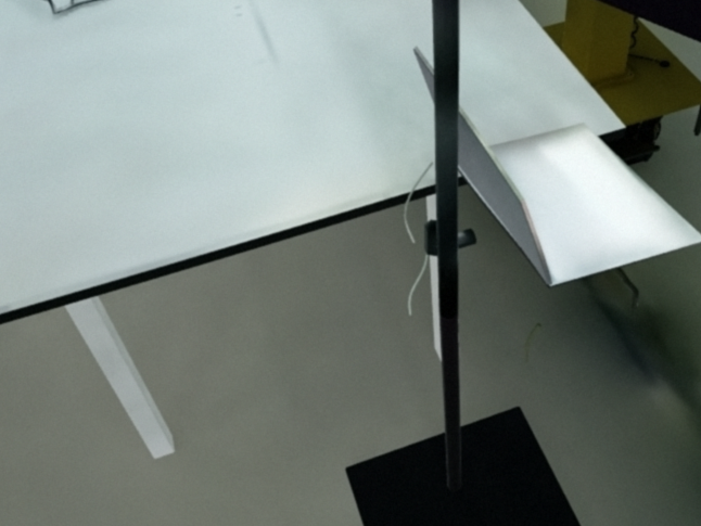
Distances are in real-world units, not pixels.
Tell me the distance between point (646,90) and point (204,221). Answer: 1.40 m
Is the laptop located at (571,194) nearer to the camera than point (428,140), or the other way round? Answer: the laptop located at (571,194)
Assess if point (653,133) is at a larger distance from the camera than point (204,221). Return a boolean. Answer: true
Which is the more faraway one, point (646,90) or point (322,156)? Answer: point (646,90)
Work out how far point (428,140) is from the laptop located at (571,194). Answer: 0.36 m
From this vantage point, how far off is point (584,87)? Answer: 1.63 m
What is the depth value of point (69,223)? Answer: 1.53 m
